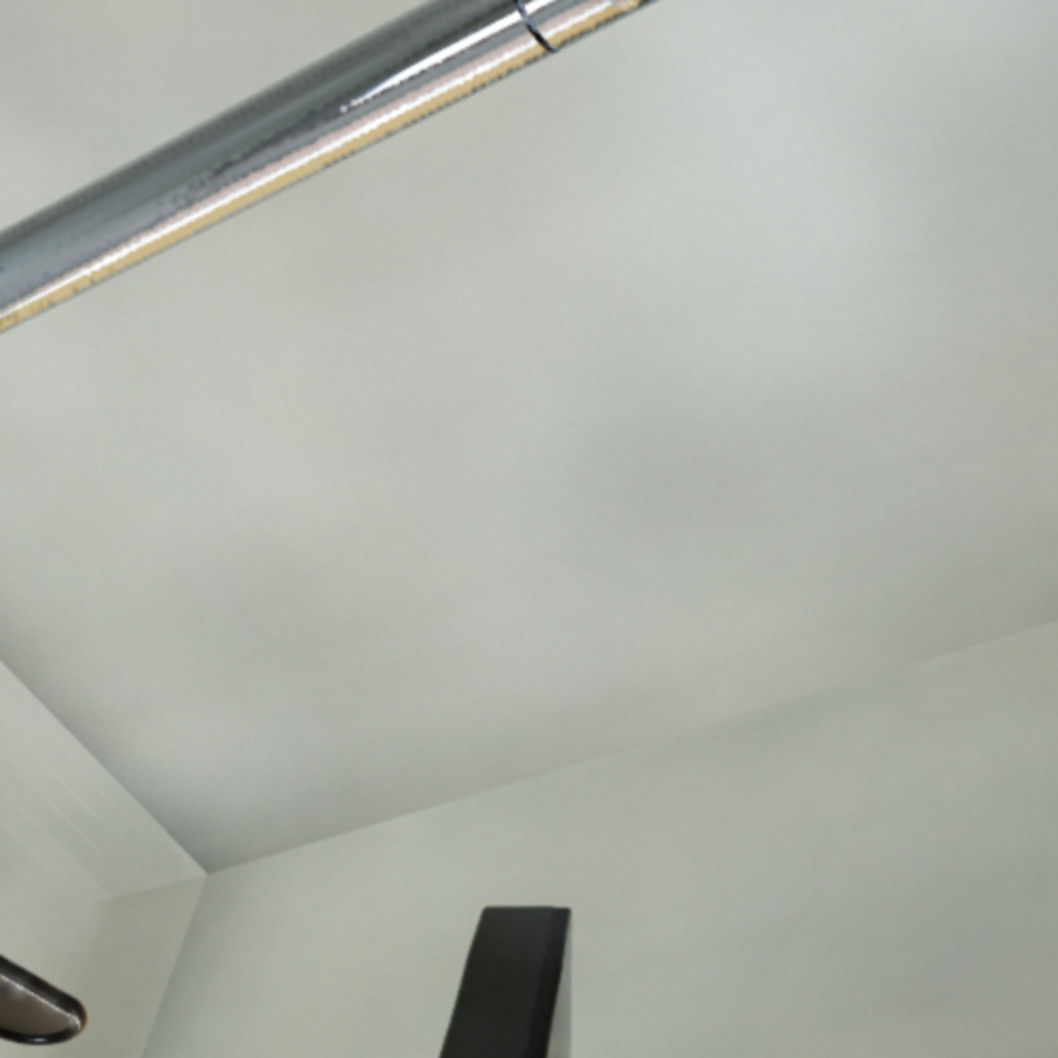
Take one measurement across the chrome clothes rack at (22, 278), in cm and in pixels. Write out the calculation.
True size ≈ 2.4 cm
Edges: (56, 201), (98, 285)
Apparent size = √((98 - 56)² + (285 - 201)²) = 94 px
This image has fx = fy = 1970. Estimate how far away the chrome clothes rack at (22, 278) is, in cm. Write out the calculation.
Distance = focal length · true size / apparent size = 1970 · 2.4 / 94 = 50.3 cm
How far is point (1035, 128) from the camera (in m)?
1.756
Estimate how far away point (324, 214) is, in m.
1.916
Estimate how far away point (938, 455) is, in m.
2.026
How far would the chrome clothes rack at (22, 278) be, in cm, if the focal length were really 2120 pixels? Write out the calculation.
Distance = focal length · true size / apparent size = 2120 · 2.4 / 94 = 54.1 cm
